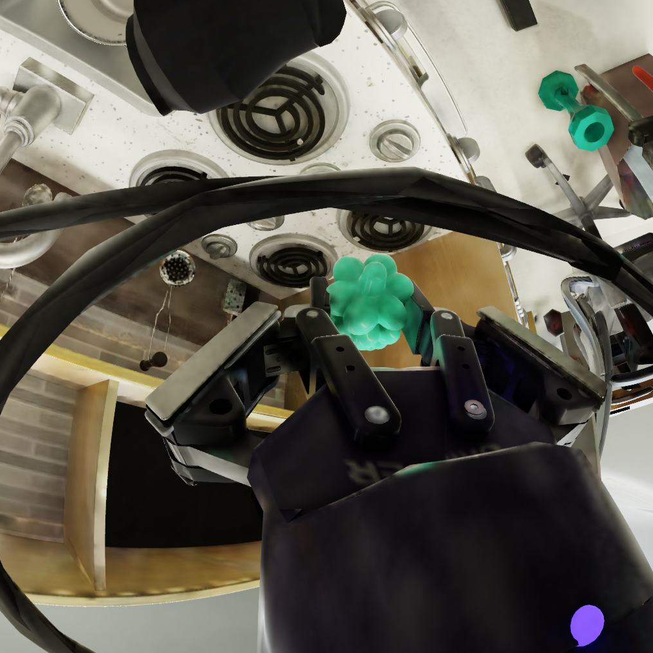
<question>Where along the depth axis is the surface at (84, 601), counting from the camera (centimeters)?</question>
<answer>About 13.4 centimeters</answer>
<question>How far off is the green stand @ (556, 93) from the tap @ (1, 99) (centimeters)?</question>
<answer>About 113.6 centimeters</answer>
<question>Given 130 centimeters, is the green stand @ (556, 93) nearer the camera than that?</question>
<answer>Yes</answer>
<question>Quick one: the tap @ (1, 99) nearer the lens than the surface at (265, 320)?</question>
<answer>No</answer>
